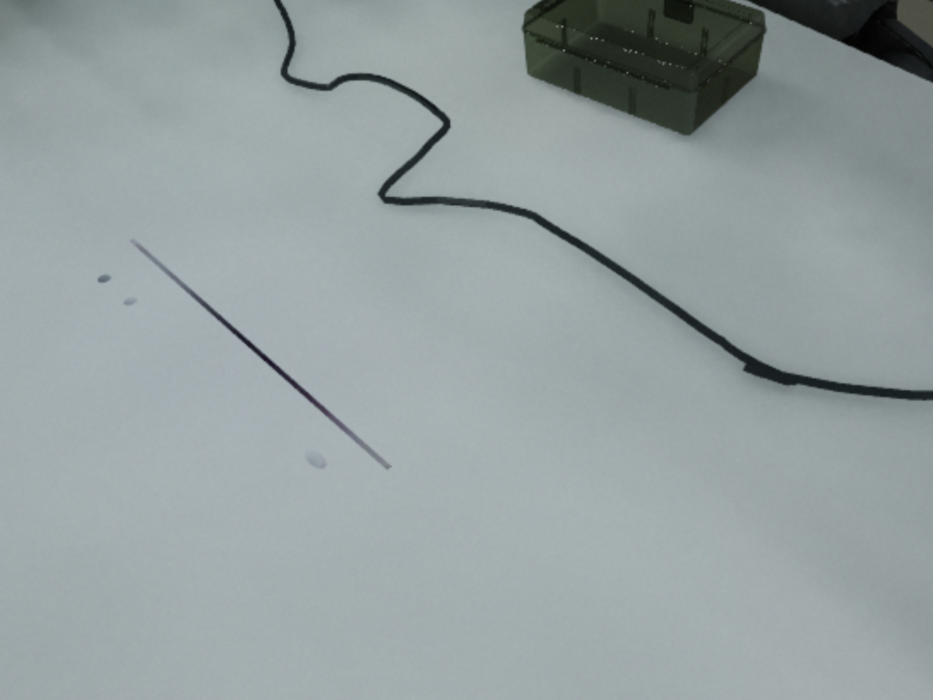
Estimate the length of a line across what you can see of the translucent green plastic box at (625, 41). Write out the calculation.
Real span ~ 18.6 cm
Edges: (526, 10), (749, 81)
Span in pixels = sqrt((749 - 526)**2 + (81 - 10)**2) = 234 px
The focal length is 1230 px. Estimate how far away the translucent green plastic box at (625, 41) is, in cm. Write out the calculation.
Distance = focal length * real span / span in pixels = 1230 * 18.6 / 234 = 97.8 cm
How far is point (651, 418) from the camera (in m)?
0.735
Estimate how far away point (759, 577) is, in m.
0.650
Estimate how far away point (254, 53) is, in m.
1.051
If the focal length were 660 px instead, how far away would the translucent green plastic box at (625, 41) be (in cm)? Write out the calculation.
Distance = focal length * real span / span in pixels = 660 * 18.6 / 234 = 52.5 cm
